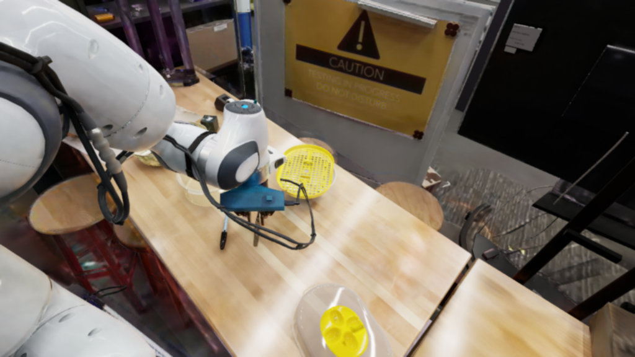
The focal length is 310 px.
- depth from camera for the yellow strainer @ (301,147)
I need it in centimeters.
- 97.5 cm.
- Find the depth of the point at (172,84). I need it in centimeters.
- 135.9 cm.
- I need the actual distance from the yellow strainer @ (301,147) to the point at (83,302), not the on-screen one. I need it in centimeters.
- 68.0 cm.
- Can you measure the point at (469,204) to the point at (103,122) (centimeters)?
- 245.4 cm.
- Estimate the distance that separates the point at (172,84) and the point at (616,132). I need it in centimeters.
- 181.9 cm.
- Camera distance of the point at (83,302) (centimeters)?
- 40.7 cm.
